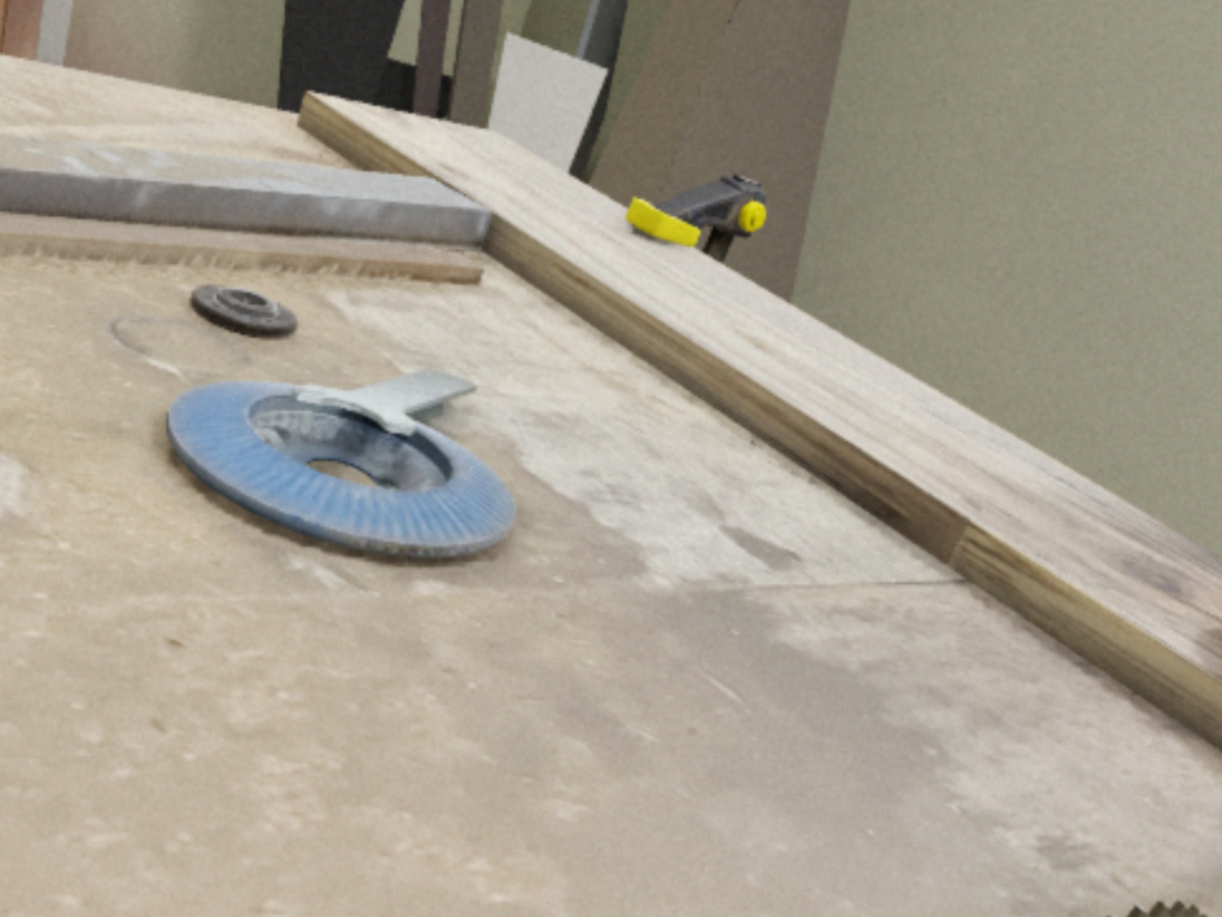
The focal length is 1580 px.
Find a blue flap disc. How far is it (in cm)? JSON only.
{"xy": [429, 469], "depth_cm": 50.0}
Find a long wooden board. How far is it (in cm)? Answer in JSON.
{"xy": [797, 384], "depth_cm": 68.9}
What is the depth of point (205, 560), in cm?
41.2
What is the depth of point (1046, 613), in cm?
57.1
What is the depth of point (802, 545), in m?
0.572
